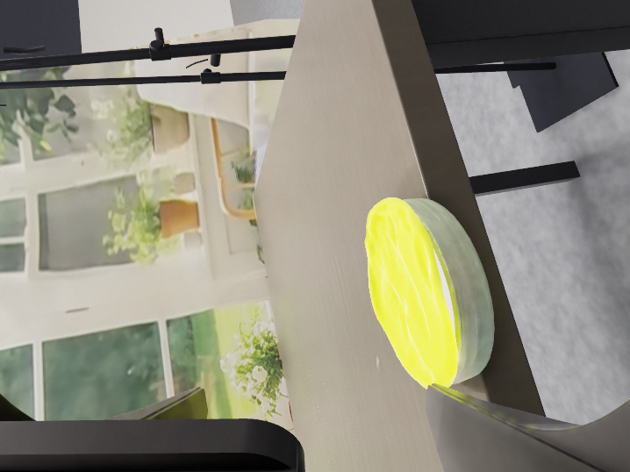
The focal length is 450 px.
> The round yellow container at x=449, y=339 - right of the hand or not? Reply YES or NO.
YES
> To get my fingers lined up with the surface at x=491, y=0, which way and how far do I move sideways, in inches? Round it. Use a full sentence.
To be in line with the surface at x=491, y=0, the fingertips should slide 5 inches to the right.
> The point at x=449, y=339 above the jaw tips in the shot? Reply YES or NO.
YES.
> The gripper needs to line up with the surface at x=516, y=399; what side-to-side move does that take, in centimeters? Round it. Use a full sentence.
Seen from the wrist camera, the surface at x=516, y=399 is offset from the fingertips by 9 centimeters to the right.
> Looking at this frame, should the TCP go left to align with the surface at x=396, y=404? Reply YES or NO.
NO
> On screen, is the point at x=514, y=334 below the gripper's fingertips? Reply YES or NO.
NO.
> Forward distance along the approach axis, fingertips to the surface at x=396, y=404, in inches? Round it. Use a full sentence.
For the fingertips to be even with the surface at x=396, y=404, the arm must advance 4 inches.
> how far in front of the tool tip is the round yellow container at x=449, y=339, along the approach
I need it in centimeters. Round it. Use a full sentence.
The approach-axis offset between the TCP and the round yellow container at x=449, y=339 is 3 centimeters.
